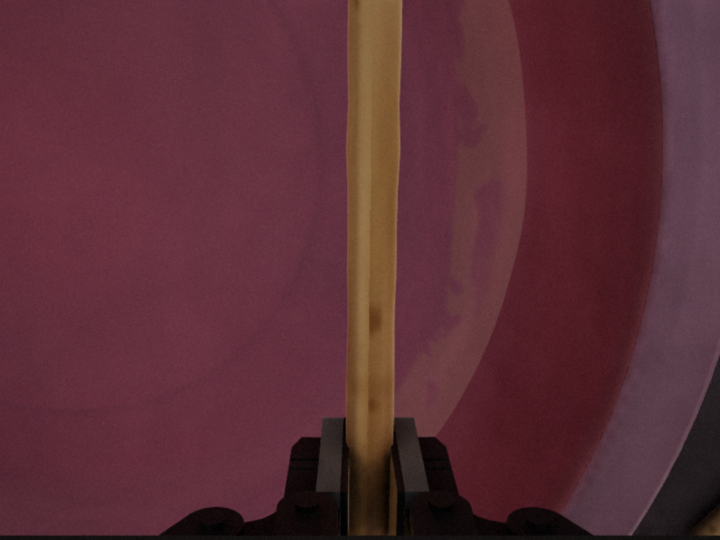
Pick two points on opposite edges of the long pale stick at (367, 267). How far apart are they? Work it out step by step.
True size ≈ 1.0 cm
Opposite edges: (347, 267), (395, 268)
Size in the image = sqrt((395 - 347)^2 + (268 - 267)^2) = 48 px
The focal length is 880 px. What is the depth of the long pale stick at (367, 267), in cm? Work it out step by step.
Depth = focal length * true size / size in the image = 880 * 1.0 / 48 = 18.3 cm
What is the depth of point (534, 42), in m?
0.29
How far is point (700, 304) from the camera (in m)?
0.26
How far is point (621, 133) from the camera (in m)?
0.26
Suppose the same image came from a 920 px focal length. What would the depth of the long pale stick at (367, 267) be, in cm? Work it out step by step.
Depth = focal length * true size / size in the image = 920 * 1.0 / 48 = 19.2 cm
